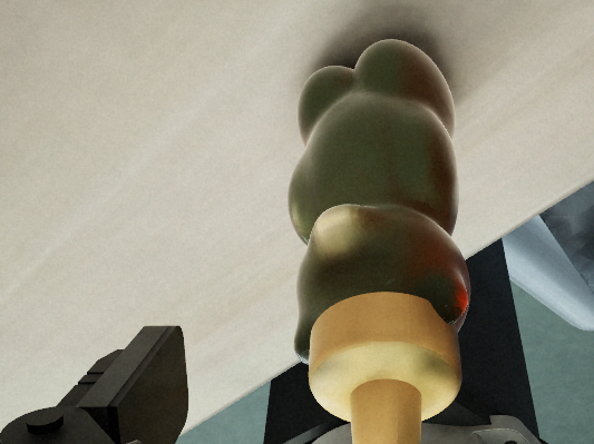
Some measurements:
> From the wrist camera view, is the honey bottle at 346,187 on the gripper's left side?
yes
> Where is the spot at 418,46 left-right relative to the gripper fingers, and how far? In cm, please.
right 1.3 cm
> Distance and direction, both horizontal and vertical, from the gripper's aim to the spot at 166,109? In cm, please.
left 9.0 cm, up 4.1 cm
> how far do the fingers have to go forward to get to the honey bottle at 346,187
In cm, please.
about 6.9 cm
> How much more must the gripper move forward for its fingers to be level with the spot at 166,109? In cm, please.
about 14.8 cm
> Would you say the spot at 426,333 is less than 1 cm from the gripper's fingertips?
no
> What is the depth gap between the gripper fingertips and the spot at 418,46, along the approach direction only? In cm, please.
about 13.5 cm
